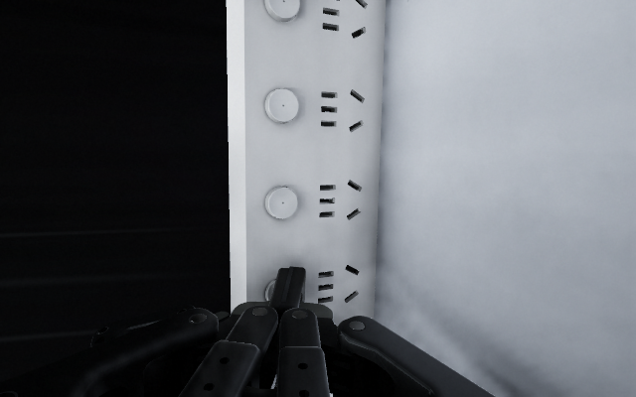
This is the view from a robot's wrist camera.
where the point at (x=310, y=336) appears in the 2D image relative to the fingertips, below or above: below
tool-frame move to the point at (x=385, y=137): right: 4.3 centimetres / up: 6.6 centimetres / forward: 2.8 centimetres
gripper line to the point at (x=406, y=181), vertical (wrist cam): up: 4.8 centimetres
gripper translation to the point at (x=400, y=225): right: 4.9 centimetres / up: 2.8 centimetres / forward: 0.8 centimetres
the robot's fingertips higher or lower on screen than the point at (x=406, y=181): lower
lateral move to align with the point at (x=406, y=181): right: 5.0 centimetres
